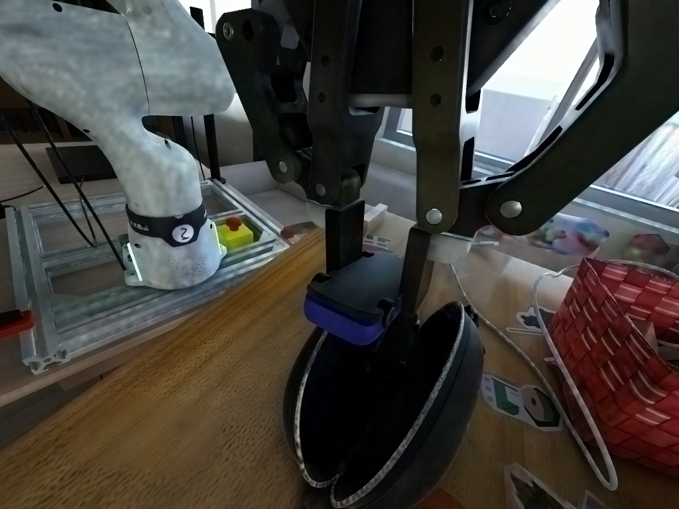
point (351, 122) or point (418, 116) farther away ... Point (351, 122).
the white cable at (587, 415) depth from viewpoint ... 15 cm.
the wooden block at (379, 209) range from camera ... 41 cm.
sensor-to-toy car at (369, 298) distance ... 10 cm.
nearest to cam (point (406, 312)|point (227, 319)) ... Point (406, 312).
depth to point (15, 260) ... 50 cm.
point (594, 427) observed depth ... 15 cm.
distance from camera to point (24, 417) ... 91 cm.
